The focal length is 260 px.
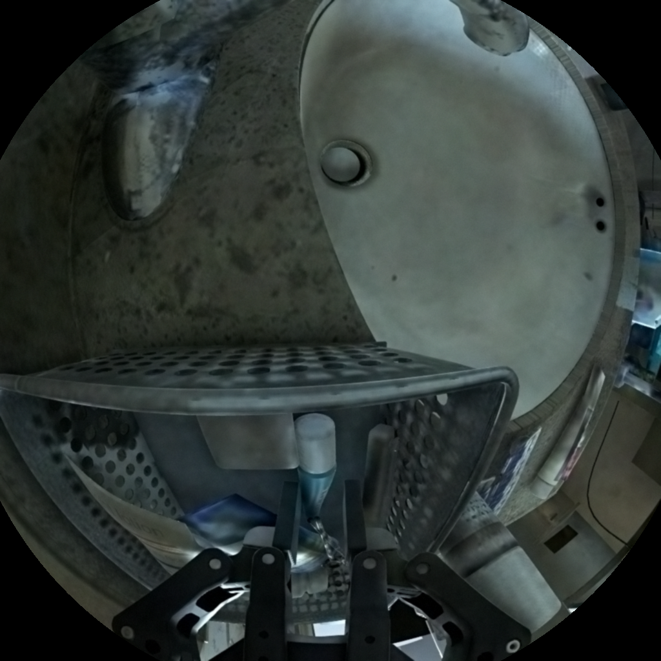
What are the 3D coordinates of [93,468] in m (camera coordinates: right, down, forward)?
(-0.101, 0.059, 0.064)

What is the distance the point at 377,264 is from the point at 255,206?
0.170 m

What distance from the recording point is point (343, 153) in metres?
0.204

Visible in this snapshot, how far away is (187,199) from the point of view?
80 millimetres

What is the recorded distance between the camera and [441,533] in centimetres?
7.0

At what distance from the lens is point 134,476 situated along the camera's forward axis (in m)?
0.088

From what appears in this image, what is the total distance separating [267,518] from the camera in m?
0.087

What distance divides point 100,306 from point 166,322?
3.9 cm

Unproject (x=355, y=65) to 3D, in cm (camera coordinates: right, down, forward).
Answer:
(2.6, -27.5, 16.3)

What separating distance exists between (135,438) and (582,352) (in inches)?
14.67

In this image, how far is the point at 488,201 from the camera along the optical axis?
0.763ft

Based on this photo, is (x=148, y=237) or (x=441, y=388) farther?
(x=148, y=237)

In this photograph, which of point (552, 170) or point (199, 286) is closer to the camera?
point (199, 286)

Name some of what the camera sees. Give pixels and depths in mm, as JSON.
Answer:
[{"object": "white tube", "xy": [159, 532], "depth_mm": 51}, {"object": "toothpaste tube", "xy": [550, 473], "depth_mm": 177}, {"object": "blue white pack", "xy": [518, 449], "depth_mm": 134}]

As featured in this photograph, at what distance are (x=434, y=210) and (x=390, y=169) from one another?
63mm

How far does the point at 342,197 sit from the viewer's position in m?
0.225

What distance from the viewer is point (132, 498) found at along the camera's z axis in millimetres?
82
